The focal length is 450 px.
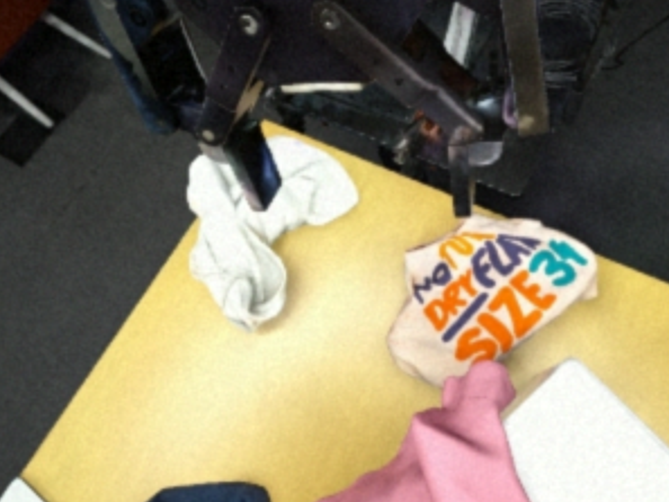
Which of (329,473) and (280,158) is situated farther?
(280,158)

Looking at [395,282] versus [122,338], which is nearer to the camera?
[395,282]

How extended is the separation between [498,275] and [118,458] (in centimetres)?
56.0

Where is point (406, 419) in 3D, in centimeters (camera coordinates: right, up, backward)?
(10.1, -20.6, -58.9)

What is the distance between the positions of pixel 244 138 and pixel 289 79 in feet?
0.147

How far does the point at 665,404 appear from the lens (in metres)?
0.496

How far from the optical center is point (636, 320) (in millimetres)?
525

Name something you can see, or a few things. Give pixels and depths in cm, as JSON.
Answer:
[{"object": "cream cloth", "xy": [539, 275], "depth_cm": 52.0}]

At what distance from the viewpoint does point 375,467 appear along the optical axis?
58.8 cm

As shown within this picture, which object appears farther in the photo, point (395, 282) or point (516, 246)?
point (395, 282)

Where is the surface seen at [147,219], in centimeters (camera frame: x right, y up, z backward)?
(-63.9, 13.5, -174.7)

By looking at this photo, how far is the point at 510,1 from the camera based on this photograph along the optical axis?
0.340 feet

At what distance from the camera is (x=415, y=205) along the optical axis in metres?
0.658

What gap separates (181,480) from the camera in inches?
26.12

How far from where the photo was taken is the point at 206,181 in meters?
0.741

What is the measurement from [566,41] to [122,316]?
5.113 feet

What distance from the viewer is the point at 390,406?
1.967 ft

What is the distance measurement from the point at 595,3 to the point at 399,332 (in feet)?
1.990
